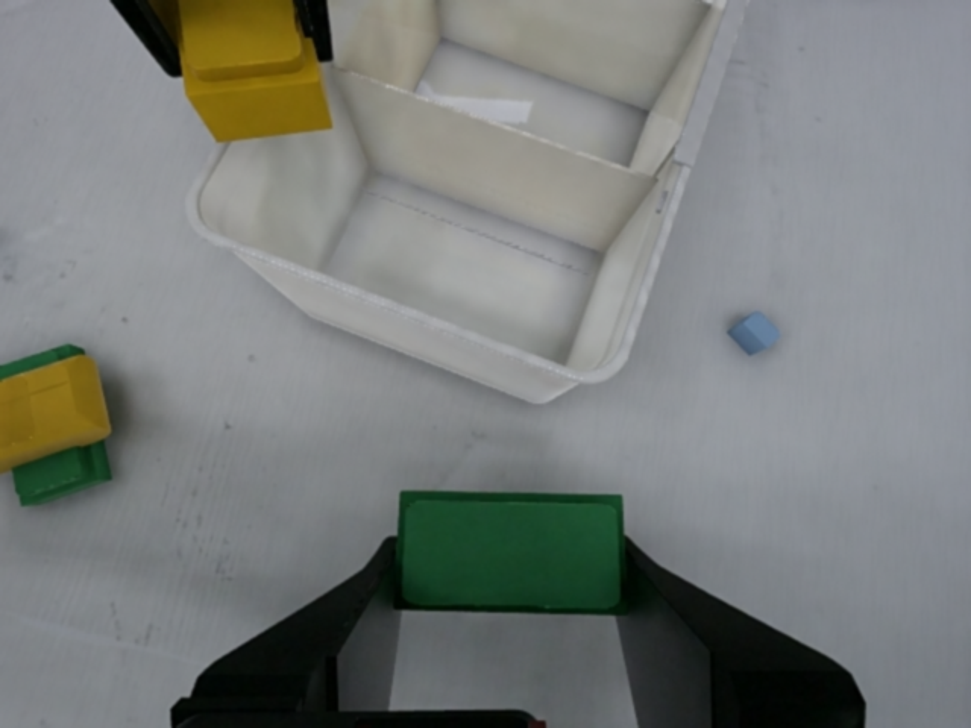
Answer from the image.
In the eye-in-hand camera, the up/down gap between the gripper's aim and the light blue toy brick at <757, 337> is 3.2 inches up.
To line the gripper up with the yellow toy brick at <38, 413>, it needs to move 7.2 inches left.
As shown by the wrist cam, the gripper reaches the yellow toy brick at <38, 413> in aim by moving up.
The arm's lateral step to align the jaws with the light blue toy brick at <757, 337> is 4.7 inches right.
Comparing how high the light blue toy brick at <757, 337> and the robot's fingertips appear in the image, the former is higher.
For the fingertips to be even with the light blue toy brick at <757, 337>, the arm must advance 2.9 inches.
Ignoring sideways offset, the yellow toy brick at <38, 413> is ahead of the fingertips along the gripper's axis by 1.5 inches.
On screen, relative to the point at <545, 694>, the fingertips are higher.
